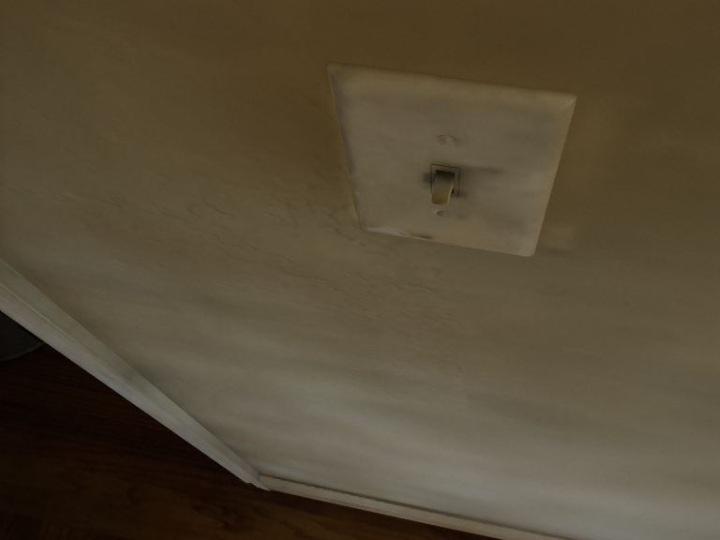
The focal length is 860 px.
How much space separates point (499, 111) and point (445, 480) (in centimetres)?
88.1

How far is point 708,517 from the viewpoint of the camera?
0.942 metres

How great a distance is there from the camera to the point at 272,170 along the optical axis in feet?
1.188

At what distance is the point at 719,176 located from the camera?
0.294 m

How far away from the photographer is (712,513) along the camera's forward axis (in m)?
0.910

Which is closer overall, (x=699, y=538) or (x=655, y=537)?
(x=699, y=538)

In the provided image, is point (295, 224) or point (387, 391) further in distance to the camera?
point (387, 391)

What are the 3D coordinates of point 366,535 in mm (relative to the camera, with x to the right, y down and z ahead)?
(11, 484, 1562)

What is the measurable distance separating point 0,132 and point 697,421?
47.2 cm

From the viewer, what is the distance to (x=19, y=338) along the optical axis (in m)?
1.682

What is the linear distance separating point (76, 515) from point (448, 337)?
130.0cm

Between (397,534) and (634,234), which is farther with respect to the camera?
(397,534)

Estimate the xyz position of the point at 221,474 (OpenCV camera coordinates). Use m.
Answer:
(-0.261, 0.387, 1.620)

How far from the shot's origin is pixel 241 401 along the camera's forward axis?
87.9 cm

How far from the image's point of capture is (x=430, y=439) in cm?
85.3

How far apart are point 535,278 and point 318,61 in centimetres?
18.0

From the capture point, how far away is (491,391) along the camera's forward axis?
0.628 metres
